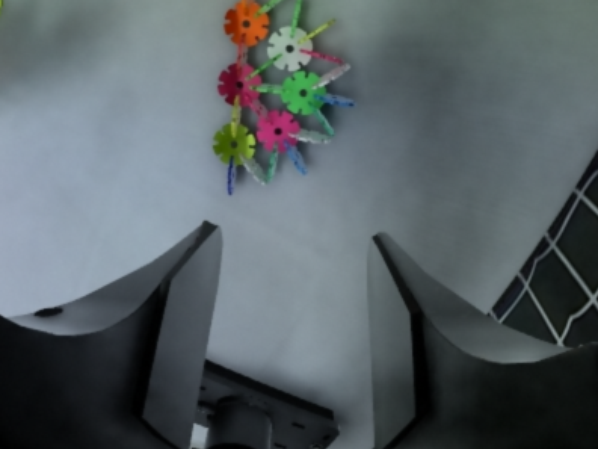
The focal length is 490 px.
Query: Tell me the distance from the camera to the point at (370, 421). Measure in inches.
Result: 20.0 in.
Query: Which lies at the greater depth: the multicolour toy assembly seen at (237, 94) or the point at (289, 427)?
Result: The point at (289, 427).
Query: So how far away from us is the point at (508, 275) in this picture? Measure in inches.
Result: 16.7 in.
